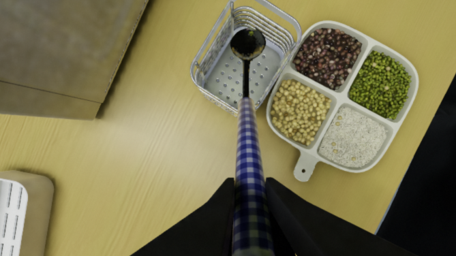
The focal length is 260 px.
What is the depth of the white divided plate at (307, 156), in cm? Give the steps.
True span: about 19.7 cm
Edges: (296, 178), (374, 39)
Span in the image = sqrt((374 - 296)^2 + (178 - 39)^2) = 159 px
Depth = focal length * true span / span in the image = 260 * 19.7 / 159 = 32.2 cm
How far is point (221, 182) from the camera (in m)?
0.355
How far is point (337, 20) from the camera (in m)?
0.343
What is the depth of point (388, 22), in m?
0.343
